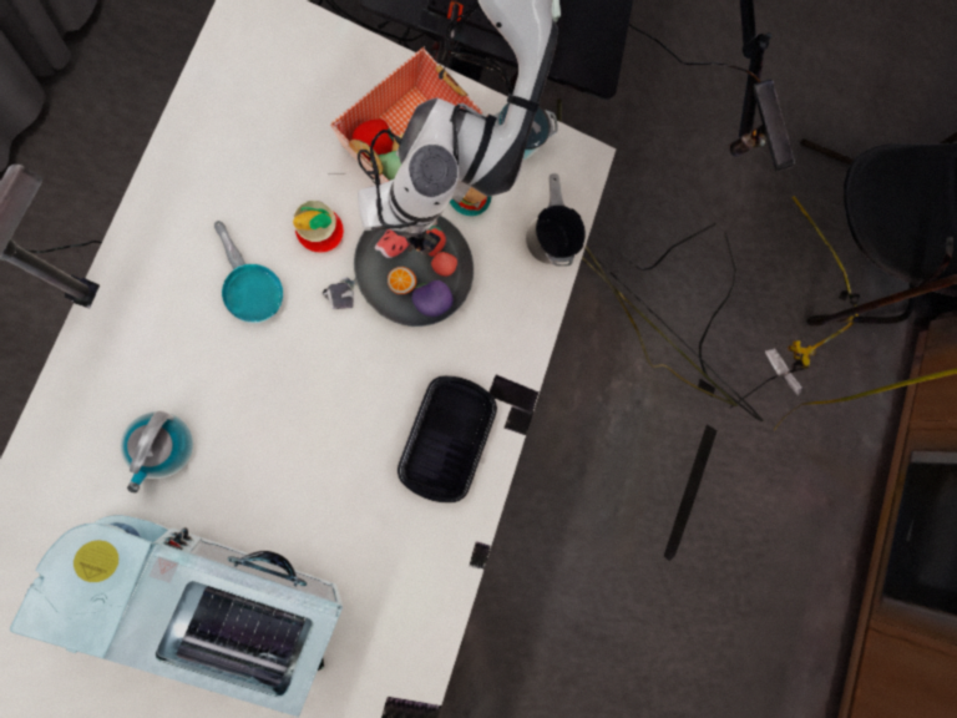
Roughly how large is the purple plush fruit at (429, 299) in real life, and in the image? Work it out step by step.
Physical size ≈ 7.6 cm
Opposite edges: (416, 306), (449, 289)
Size in pixels = sqrt((449 - 416)^2 + (306 - 289)^2) = 37 px
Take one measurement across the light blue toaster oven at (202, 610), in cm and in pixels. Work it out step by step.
Physical size ≈ 44.8 cm
Opposite edges: (38, 564), (326, 646)
Size in pixels = sqrt((326 - 38)^2 + (646 - 564)^2) = 299 px
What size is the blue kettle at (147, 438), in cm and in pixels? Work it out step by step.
Physical size ≈ 12.0 cm
Opposite edges: (137, 416), (166, 475)
Size in pixels = sqrt((166 - 137)^2 + (475 - 416)^2) = 66 px
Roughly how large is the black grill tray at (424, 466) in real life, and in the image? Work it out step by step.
Physical size ≈ 25.2 cm
Opposite edges: (426, 498), (468, 380)
Size in pixels = sqrt((468 - 426)^2 + (498 - 380)^2) = 125 px
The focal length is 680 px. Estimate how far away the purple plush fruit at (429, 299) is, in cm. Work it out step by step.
Distance = focal length * physical size / size in pixels = 680 * 7.6 / 37 = 139.7 cm
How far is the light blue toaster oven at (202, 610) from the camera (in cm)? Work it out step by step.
Distance = focal length * physical size / size in pixels = 680 * 44.8 / 299 = 101.9 cm
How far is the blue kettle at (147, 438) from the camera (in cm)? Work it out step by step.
Distance = focal length * physical size / size in pixels = 680 * 12.0 / 66 = 123.6 cm
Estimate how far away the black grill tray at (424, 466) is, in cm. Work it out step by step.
Distance = focal length * physical size / size in pixels = 680 * 25.2 / 125 = 137.1 cm
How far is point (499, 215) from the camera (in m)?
1.487
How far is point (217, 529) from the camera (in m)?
1.267
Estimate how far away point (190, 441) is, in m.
1.247
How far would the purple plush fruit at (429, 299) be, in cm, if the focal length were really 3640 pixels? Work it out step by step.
Distance = focal length * physical size / size in pixels = 3640 * 7.6 / 37 = 747.7 cm
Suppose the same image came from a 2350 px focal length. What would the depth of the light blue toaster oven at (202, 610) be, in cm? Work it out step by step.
Distance = focal length * physical size / size in pixels = 2350 * 44.8 / 299 = 352.1 cm
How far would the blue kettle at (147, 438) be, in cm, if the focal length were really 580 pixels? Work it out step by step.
Distance = focal length * physical size / size in pixels = 580 * 12.0 / 66 = 105.5 cm
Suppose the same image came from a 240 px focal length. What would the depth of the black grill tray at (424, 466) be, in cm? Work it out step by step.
Distance = focal length * physical size / size in pixels = 240 * 25.2 / 125 = 48.4 cm
